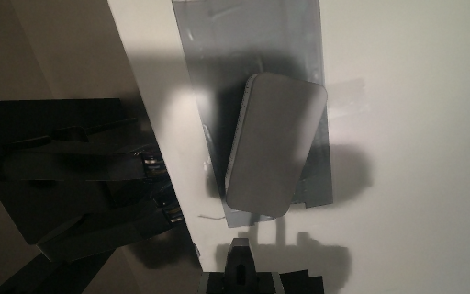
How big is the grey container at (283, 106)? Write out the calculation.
Physical size: about 15.9 cm
Edges: (258, 213), (290, 77)
Size in the image = sqrt((290 - 258)^2 + (213 - 77)^2) = 140 px
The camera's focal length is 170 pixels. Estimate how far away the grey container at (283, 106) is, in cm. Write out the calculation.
Depth = focal length * physical size / size in the image = 170 * 15.9 / 140 = 19.3 cm
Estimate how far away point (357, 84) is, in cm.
22.8
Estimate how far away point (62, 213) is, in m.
0.668
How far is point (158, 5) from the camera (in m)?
0.204
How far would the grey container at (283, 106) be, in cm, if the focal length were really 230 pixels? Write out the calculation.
Depth = focal length * physical size / size in the image = 230 * 15.9 / 140 = 26.1 cm
